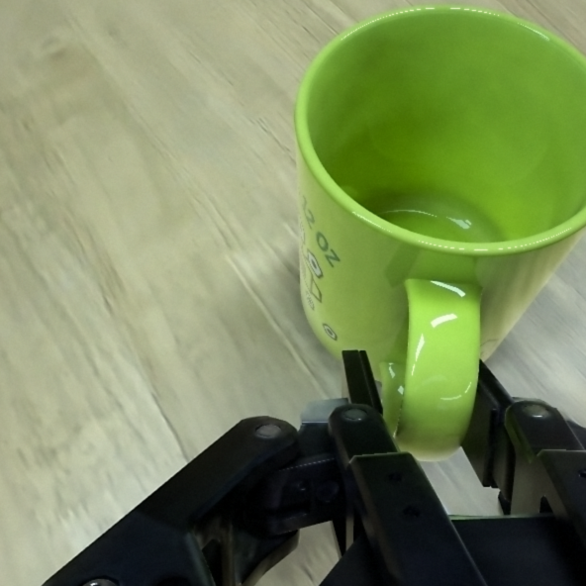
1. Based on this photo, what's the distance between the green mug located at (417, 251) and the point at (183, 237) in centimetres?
13.7 centimeters
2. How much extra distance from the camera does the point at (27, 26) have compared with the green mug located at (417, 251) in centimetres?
17.7 centimeters
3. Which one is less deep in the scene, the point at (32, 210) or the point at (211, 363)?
the point at (211, 363)
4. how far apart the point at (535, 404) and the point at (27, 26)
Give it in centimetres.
31.3 centimeters
